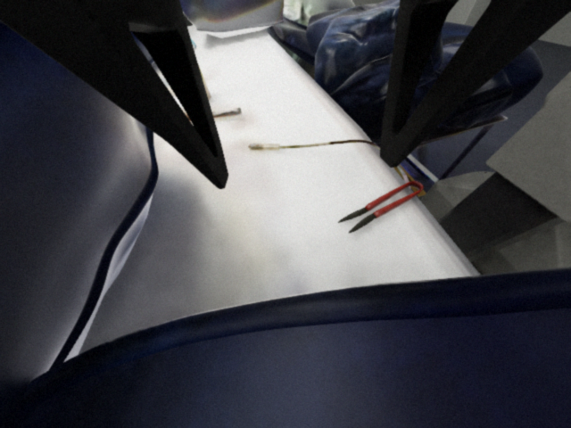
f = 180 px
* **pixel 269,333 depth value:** 6.1 cm
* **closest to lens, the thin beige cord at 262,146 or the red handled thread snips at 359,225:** the red handled thread snips
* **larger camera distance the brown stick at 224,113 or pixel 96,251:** the brown stick at 224,113
